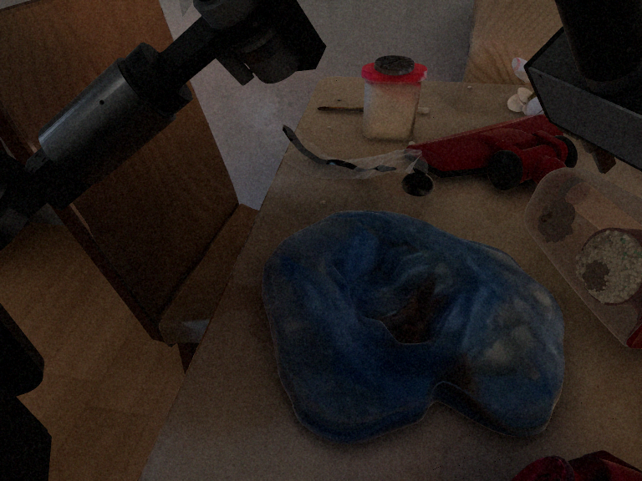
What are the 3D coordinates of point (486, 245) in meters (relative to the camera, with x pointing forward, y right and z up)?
(0.503, 0.189, -0.006)

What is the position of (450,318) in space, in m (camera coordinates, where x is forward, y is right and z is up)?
(0.422, 0.123, -0.075)

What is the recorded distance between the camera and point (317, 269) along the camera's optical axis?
451 millimetres

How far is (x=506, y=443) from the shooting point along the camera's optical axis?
1.215ft

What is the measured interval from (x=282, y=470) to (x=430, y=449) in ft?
0.405

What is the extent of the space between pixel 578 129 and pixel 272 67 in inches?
12.59

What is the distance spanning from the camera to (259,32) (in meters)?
0.466

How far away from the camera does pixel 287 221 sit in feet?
1.955

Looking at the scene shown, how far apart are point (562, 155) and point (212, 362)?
538 millimetres

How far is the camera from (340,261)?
48.4 cm

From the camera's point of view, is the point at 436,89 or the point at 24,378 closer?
the point at 24,378

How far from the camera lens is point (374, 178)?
66.9cm

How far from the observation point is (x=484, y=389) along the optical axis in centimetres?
36.6

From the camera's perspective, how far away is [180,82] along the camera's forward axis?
48.7 cm

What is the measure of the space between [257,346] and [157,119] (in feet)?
0.898

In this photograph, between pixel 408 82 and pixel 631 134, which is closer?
pixel 631 134

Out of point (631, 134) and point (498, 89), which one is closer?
point (631, 134)
